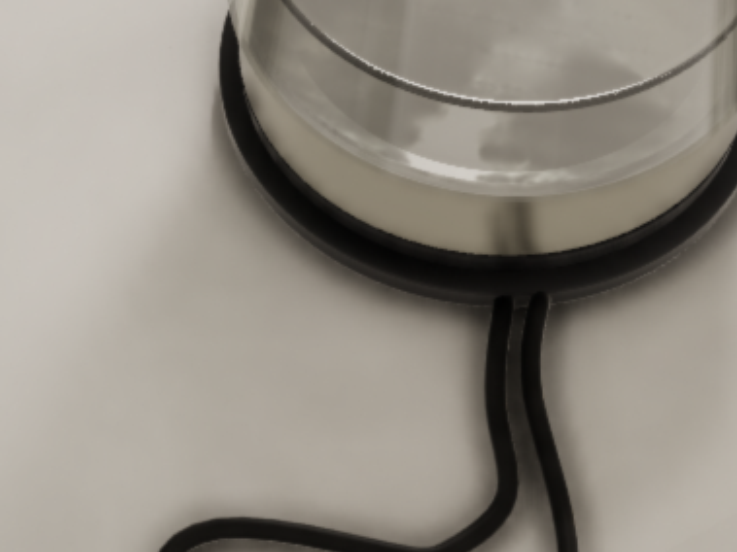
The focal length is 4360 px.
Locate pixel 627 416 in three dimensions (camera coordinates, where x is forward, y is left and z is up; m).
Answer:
(1.271, -0.075, -0.041)

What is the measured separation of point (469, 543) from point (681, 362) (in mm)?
94

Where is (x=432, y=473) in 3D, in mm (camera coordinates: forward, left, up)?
(1257, -18, -57)

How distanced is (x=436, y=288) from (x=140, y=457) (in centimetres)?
10.2

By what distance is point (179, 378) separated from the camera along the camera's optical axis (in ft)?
4.17

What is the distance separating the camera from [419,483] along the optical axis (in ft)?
4.12

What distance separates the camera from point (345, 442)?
1.26 m

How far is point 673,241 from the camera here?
129.5 cm

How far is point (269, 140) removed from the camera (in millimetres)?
1297

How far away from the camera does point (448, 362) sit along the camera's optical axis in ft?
4.20

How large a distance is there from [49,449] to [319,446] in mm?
78

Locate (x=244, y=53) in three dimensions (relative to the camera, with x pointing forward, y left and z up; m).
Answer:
(1.295, 0.037, 0.066)

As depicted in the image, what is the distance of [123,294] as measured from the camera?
1.29 m

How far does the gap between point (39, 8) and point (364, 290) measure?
0.14m

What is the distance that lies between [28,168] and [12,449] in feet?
0.33

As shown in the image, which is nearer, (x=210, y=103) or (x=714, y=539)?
(x=714, y=539)

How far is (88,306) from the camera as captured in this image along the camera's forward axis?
1.28 m

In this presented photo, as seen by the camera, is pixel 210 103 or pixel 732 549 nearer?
pixel 732 549

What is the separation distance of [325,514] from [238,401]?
0.151ft

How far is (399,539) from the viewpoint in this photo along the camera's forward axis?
1243mm
